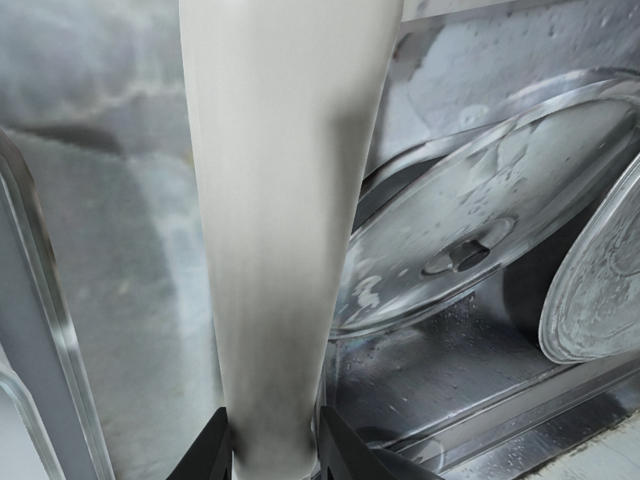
Please find the distance between the silver metal lid at column 533, row 151 and the gripper's fingertips. -> 25.6 cm
